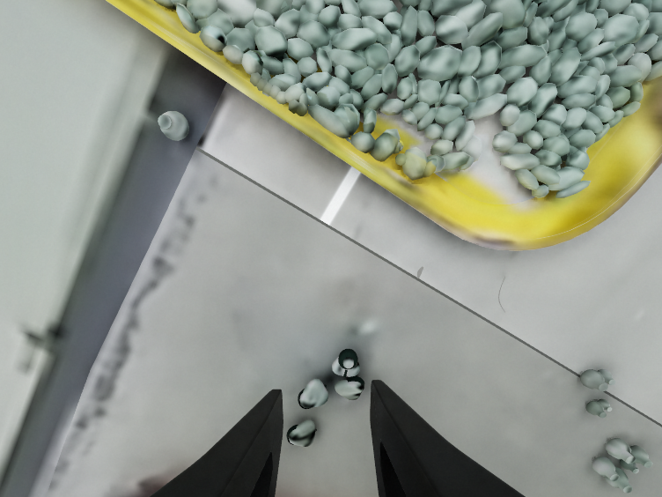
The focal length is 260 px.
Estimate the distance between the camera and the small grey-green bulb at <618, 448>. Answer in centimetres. 11.1 cm.
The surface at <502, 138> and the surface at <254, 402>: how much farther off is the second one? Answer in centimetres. 2.7 cm.
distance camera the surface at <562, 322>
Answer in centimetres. 10.3 cm.
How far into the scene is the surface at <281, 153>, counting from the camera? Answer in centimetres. 9.0 cm.
